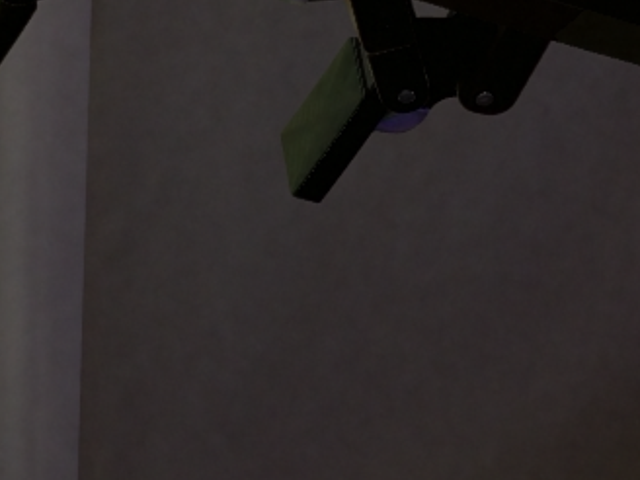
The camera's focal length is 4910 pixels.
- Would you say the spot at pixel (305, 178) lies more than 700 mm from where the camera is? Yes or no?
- Yes.
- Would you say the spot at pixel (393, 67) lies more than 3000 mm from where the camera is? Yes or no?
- No.
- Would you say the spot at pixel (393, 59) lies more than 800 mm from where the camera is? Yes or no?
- Yes.
